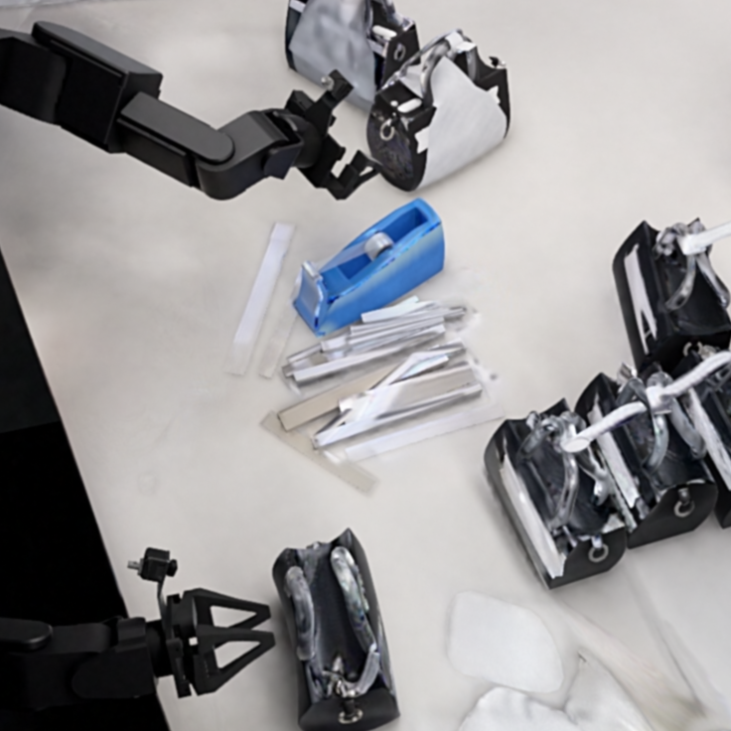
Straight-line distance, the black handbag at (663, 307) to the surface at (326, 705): 0.64 meters.
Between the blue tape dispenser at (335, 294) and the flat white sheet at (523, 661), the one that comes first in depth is the flat white sheet.
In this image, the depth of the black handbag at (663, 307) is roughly 1.48 meters.
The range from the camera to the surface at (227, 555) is 1.47 meters.
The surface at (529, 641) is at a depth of 1.41 meters.
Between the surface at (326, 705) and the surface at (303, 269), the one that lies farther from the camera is the surface at (303, 269).
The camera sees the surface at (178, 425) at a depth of 1.57 meters.
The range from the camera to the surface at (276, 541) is 1.48 meters.
